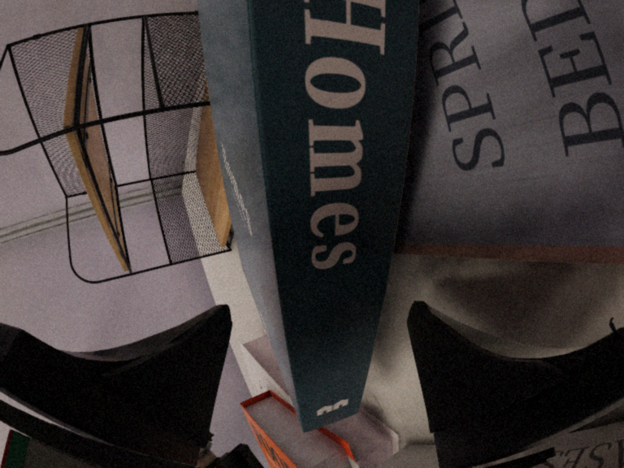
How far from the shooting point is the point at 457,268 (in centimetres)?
14.1

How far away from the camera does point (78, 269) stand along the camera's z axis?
0.700 meters

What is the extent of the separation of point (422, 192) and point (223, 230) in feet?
1.242

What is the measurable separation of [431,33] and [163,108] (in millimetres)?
186

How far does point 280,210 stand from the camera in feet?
0.255

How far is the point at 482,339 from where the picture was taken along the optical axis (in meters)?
0.086

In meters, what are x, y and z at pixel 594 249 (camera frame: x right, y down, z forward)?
(0.064, 0.003, 0.052)

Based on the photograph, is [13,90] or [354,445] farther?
[13,90]

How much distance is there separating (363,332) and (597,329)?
0.321 feet

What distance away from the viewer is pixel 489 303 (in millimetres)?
128

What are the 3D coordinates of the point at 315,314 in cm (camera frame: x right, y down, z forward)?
(0.1, 2.8, 10.7)

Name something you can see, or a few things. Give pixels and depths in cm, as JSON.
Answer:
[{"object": "dark teal book", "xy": [318, 206], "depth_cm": 8.1}, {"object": "black wire shelf", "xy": [92, 176], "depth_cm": 21.3}]

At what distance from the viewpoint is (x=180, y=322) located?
786 millimetres

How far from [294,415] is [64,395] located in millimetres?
283

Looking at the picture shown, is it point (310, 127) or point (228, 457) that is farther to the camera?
point (228, 457)

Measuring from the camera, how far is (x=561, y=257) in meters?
0.060

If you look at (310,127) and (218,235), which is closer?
(310,127)

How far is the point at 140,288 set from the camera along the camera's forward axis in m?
0.766
